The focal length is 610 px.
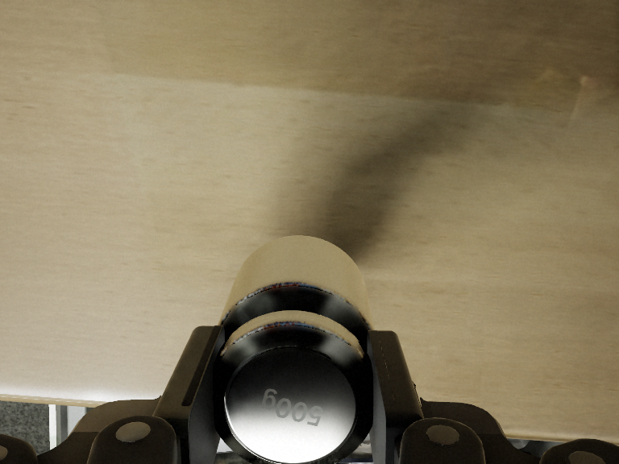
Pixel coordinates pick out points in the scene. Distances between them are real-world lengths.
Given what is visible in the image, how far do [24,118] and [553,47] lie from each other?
0.537ft

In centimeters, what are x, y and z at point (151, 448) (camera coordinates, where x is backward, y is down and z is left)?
(-8.7, 3.1, 2.2)

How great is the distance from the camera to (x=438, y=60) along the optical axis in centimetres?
18.6

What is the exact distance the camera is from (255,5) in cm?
18.2

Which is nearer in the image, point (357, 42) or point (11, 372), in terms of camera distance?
point (357, 42)

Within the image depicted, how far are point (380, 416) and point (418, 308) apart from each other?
103 millimetres

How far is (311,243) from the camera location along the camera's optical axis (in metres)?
0.163

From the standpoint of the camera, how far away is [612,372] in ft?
0.700

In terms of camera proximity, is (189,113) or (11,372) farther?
(11,372)

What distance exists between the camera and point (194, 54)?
185 millimetres

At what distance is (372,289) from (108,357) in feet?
0.307

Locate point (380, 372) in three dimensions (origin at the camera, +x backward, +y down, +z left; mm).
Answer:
(-111, 26, -13)

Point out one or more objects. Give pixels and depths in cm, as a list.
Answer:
- weight (305, 295): 13.2 cm

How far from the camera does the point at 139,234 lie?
20.0 centimetres

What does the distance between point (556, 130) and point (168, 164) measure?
0.402 ft

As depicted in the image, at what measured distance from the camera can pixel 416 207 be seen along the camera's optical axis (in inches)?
7.79

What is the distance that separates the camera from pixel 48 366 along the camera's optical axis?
211mm
